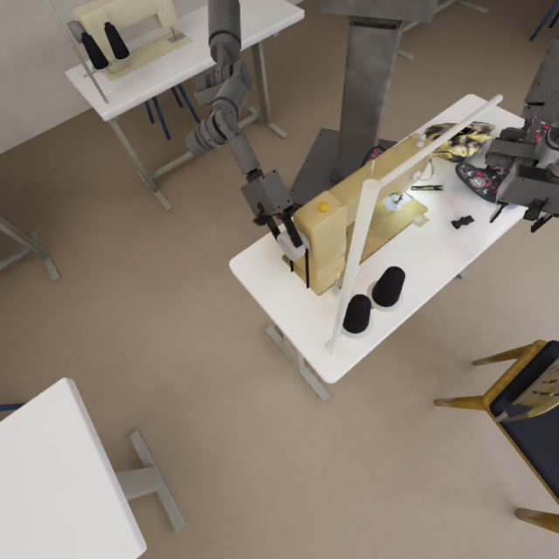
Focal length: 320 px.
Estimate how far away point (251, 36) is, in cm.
161.1
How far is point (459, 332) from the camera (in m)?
1.552
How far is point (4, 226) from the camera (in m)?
1.667
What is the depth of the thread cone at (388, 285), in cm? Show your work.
Real span ~ 5.7 cm
Edges: (376, 282), (401, 290)
Span in pixels = sqrt((401 - 376)**2 + (290 - 282)**2) = 26 px
Distance from the camera = focal length * real span / span in pixels = 320 * 5.7 / 26 = 70.2 cm
